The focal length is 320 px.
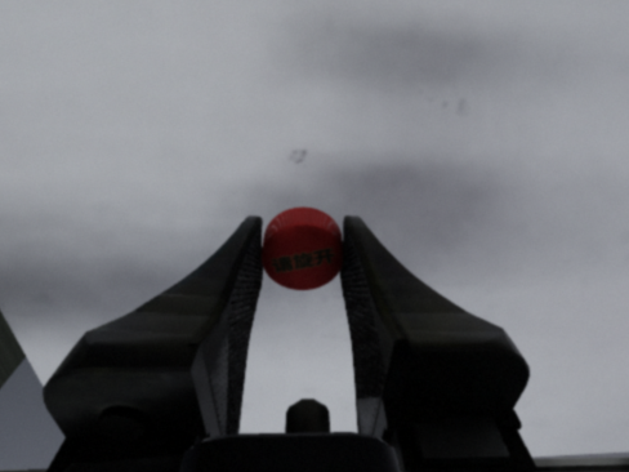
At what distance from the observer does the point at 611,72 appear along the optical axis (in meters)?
0.147

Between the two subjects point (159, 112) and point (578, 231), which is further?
point (578, 231)

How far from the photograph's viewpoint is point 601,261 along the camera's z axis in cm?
21.7

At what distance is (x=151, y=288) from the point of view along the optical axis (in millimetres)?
210

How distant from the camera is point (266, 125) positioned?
154mm

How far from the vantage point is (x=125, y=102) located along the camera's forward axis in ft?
0.474

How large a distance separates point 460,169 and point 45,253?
0.794 ft

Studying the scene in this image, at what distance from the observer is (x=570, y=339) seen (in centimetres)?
26.2

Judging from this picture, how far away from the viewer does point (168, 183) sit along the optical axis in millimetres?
169

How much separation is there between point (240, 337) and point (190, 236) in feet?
0.378

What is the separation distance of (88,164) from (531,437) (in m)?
0.446

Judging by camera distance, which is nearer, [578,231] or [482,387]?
[482,387]

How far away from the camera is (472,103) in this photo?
0.500ft

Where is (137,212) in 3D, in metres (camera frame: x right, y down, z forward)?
(-0.098, -0.016, 0.178)

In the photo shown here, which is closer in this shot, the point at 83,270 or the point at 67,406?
the point at 67,406

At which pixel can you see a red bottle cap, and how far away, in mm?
(295, 262), 116 mm

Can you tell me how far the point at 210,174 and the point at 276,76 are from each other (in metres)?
0.061

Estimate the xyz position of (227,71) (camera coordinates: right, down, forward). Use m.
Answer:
(-0.040, -0.077, 0.139)
